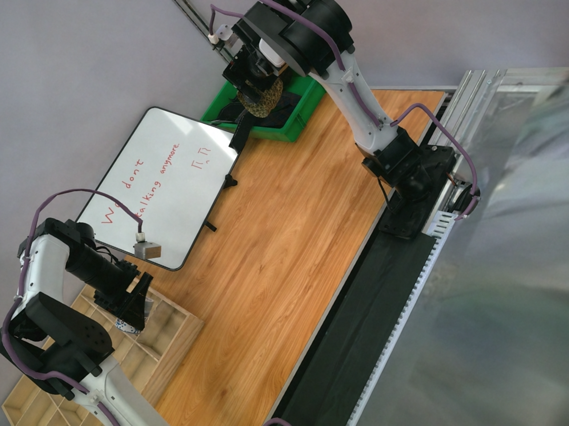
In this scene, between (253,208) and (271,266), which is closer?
(271,266)

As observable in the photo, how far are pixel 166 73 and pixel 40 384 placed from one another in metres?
0.95

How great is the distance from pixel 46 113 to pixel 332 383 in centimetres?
92.3

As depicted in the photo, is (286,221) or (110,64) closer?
(286,221)

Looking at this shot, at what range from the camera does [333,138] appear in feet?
3.74

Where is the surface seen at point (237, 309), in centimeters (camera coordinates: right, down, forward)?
(-9.9, 20.4, 101.7)

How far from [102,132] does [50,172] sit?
0.552 feet

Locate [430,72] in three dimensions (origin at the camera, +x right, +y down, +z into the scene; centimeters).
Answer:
(33.0, -31.8, 108.8)

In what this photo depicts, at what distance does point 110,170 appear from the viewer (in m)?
1.25

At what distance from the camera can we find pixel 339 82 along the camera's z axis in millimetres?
683

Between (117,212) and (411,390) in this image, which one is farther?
(117,212)

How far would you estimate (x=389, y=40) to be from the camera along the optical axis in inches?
41.86

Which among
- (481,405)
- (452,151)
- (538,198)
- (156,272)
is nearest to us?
(481,405)

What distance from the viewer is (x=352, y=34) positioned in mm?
1111

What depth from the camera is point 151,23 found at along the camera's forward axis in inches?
51.45

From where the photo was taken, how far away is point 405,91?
108.9 centimetres

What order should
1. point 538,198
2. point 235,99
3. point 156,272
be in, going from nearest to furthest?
1. point 538,198
2. point 156,272
3. point 235,99

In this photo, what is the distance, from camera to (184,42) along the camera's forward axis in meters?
1.38

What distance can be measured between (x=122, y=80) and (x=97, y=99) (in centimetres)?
8.7

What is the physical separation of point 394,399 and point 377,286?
196mm

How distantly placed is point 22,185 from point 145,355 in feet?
1.68

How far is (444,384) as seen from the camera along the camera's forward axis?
70.0cm

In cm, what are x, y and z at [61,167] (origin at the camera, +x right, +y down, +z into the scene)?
(-56.6, -11.6, 121.9)
